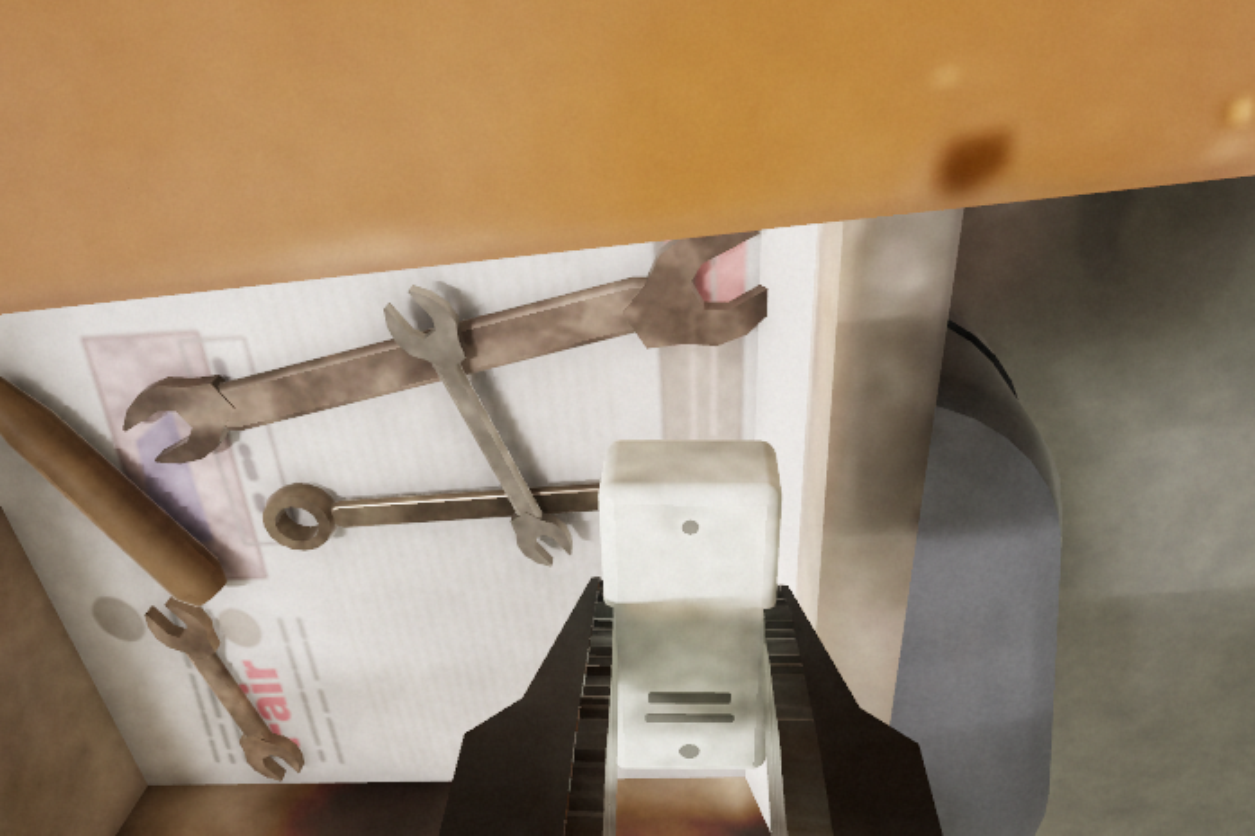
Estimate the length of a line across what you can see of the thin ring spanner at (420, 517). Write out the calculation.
Physical size ≈ 7.2 cm
Edge pixels: (262, 517), (510, 517)
Size in pixels = 510 − 262 = 248 px
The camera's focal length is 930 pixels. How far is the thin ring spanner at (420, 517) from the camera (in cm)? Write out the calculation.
Distance from the camera = focal length × physical size ÷ size in pixels = 930 × 7.2 ÷ 248 = 27.0 cm
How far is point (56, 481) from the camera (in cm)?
25.9
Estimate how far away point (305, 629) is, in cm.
30.4
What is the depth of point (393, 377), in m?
0.253
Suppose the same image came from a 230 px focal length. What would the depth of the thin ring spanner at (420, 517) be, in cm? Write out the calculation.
Distance from the camera = focal length × physical size ÷ size in pixels = 230 × 7.2 ÷ 248 = 6.7 cm
